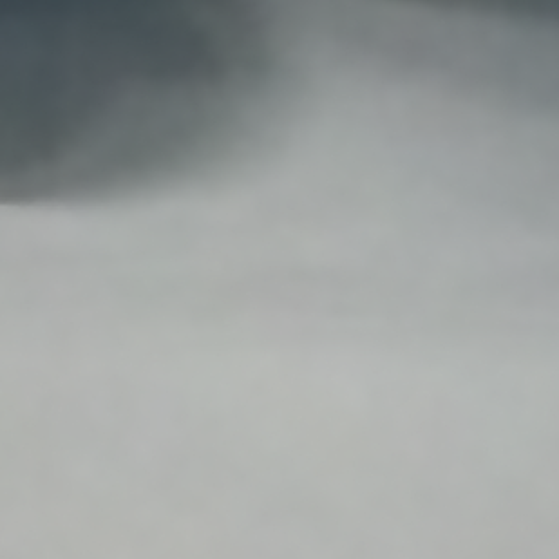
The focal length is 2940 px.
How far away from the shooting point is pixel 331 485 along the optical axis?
1.046 feet

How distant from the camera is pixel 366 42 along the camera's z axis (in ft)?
1.370

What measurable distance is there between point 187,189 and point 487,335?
0.043 m

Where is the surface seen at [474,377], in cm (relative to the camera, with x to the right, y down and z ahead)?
(2.3, 1.2, 34.6)

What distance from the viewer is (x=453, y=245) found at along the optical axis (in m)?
0.373

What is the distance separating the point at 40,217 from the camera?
35.2cm

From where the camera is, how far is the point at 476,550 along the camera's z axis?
315 mm

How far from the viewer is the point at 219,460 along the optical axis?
317mm

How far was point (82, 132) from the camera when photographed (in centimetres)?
37.2

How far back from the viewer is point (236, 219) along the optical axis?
14.32 inches

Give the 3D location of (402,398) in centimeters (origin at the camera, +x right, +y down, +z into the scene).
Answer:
(1.4, 1.4, 33.8)

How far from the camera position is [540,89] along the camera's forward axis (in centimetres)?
41.9

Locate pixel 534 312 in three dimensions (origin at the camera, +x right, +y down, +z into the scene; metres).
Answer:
(0.032, 0.004, 0.363)
